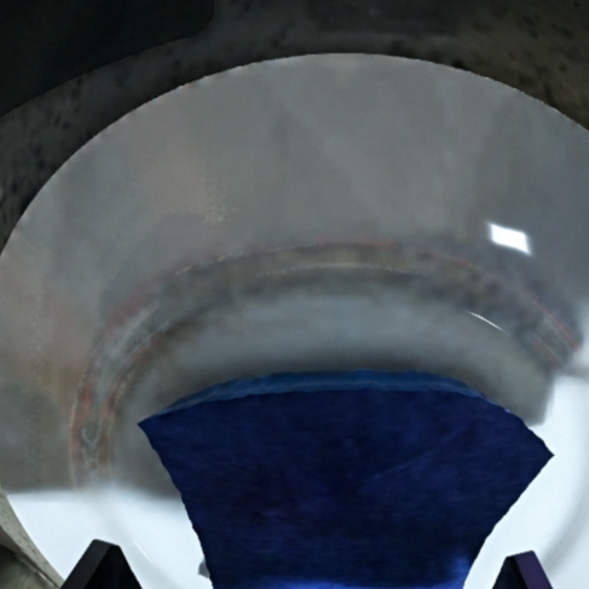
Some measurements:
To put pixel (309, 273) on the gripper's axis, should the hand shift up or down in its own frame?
up

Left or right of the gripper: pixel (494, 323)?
right

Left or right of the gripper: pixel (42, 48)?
left

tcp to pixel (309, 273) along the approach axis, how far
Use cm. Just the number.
0.9

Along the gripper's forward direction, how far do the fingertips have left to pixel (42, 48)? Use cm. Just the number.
1.7

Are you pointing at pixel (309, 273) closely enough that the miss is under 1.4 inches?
no

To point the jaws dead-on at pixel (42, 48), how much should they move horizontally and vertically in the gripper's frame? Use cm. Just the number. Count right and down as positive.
[-7.8, -13.5]

